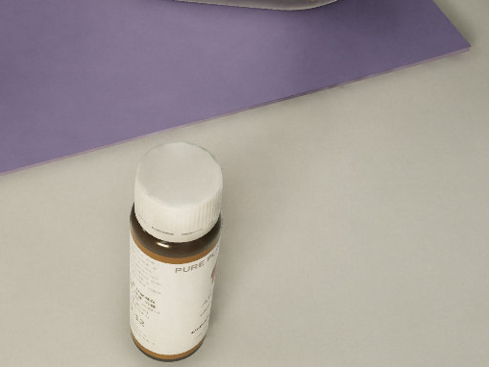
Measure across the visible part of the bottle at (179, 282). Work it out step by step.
Real size: about 2.3 cm
Edges: (129, 280), (213, 285)
Size in pixels = sqrt((213 - 129)^2 + (285 - 280)^2) = 84 px
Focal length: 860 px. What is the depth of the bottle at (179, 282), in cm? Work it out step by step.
Depth = focal length * real size / size in pixels = 860 * 2.3 / 84 = 23.5 cm
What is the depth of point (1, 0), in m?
0.351
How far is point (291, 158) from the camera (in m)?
0.319
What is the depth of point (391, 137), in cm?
33.2
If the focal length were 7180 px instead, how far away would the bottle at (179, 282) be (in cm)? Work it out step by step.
Depth = focal length * real size / size in pixels = 7180 * 2.3 / 84 = 196.6 cm
